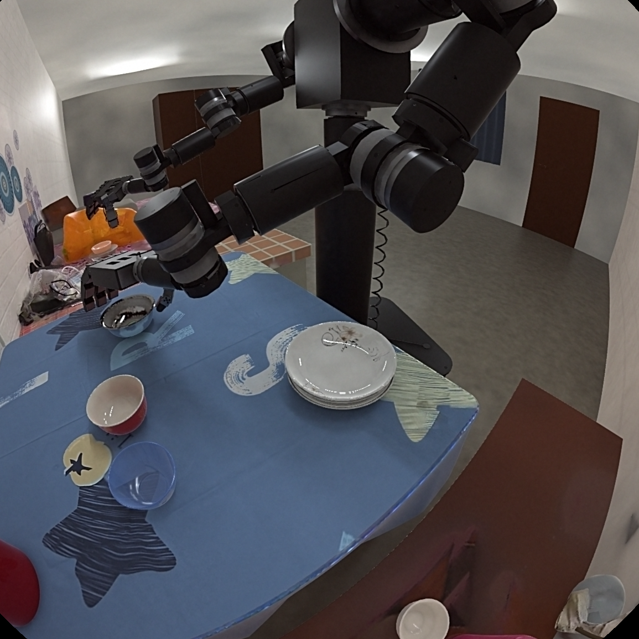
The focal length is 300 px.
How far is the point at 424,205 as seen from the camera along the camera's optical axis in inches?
12.22

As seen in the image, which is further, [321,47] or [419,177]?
[321,47]

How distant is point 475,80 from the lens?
9.46 inches

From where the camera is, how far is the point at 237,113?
0.832 meters

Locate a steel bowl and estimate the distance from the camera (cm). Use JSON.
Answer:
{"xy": [119, 323], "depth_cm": 61.1}

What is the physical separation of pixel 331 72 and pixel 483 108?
37.6cm

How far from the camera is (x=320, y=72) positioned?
0.519m

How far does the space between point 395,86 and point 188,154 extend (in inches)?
24.71

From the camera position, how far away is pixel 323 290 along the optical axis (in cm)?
87.0

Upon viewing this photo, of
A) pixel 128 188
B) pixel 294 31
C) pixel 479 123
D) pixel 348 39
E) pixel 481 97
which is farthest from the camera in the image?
pixel 128 188

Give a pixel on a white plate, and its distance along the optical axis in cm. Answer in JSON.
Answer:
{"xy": [336, 363], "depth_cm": 48.6}

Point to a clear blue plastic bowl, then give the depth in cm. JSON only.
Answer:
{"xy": [135, 465], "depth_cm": 32.7}

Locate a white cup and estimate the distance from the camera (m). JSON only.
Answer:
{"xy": [415, 633], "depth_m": 0.272}

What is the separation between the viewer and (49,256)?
1170 millimetres

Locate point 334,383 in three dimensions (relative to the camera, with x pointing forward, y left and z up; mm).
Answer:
(451, -24, -96)

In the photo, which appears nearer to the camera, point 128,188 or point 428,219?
point 428,219

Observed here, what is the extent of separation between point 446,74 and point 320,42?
420 mm

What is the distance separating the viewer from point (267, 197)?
329 mm

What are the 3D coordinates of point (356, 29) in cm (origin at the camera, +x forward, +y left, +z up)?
(37.0, -7.2, 53.3)

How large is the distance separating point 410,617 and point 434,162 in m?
0.648

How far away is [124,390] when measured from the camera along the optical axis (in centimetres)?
42.1
